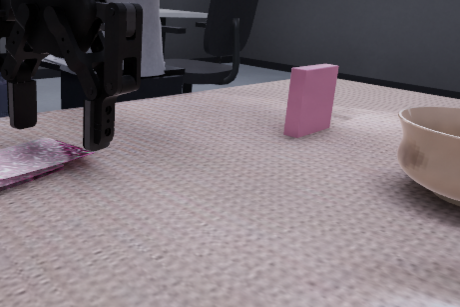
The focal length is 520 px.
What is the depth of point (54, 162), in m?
0.372
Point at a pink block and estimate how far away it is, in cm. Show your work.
Pixel: (312, 115)
Opposite edges: (306, 134), (315, 65)
Apparent size = √((315 − 306)² + (134 − 65)²) = 70 px
Real size ≈ 6.9 cm
Depth = focal length × real size / apparent size = 520 × 6.9 / 70 = 51.3 cm
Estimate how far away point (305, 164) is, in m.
0.428
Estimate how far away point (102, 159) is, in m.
0.406
